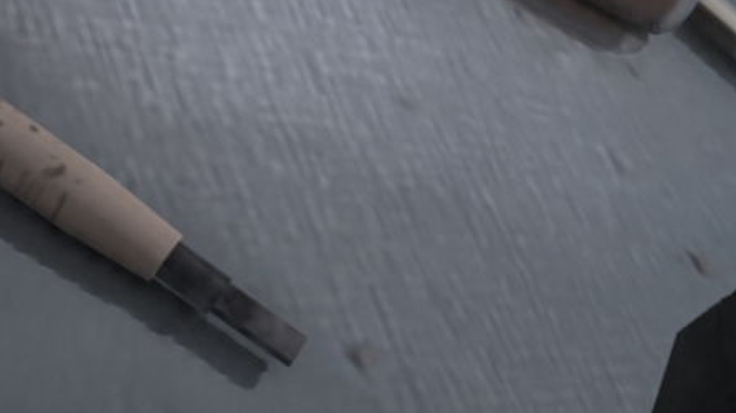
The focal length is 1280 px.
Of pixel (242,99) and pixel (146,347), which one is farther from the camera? Pixel (242,99).
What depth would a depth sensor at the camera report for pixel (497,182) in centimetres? 31.1 cm.
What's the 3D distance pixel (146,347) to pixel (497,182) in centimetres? 11.0 cm.
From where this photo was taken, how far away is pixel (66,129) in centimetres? 25.5 cm.
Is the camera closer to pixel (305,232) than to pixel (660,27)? Yes.
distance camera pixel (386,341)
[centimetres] 26.2 cm.
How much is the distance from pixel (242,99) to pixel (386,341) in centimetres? 6.4 cm.
